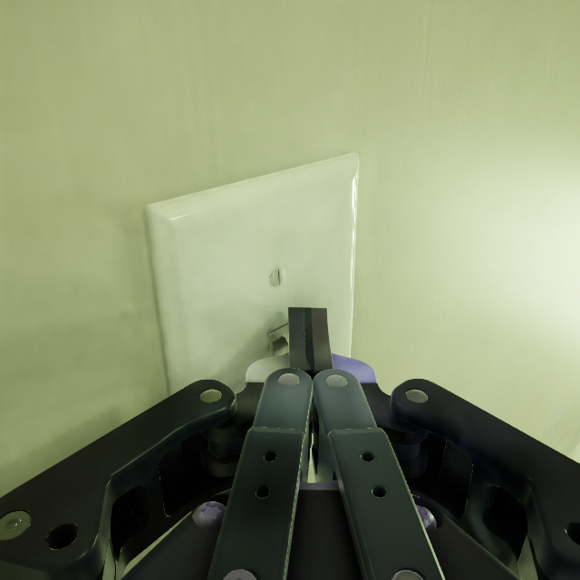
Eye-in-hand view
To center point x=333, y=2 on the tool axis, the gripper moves 0.7 cm right and 9.8 cm up.
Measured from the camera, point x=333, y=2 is 15.6 cm away.
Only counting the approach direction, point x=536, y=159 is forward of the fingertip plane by 14.6 cm.
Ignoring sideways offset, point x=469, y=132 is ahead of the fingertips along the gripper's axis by 8.9 cm.
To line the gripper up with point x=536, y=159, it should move 13.2 cm right and 2.4 cm up.
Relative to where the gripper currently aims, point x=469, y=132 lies 7.4 cm right and 4.9 cm up.
